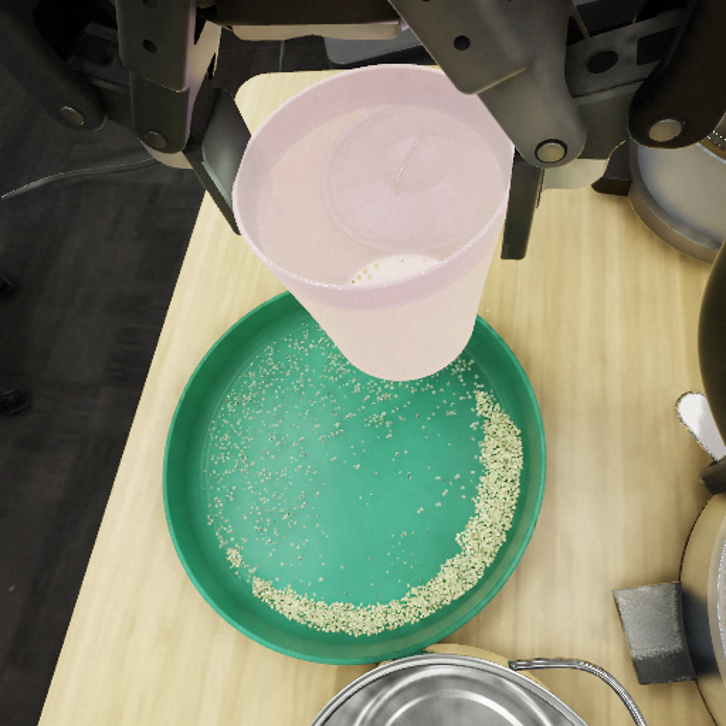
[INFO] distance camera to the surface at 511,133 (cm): 10
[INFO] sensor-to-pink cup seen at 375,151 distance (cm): 17
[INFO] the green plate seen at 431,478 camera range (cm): 25
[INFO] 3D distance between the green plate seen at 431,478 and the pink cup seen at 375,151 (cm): 15
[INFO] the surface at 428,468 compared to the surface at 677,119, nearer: surface at 677,119
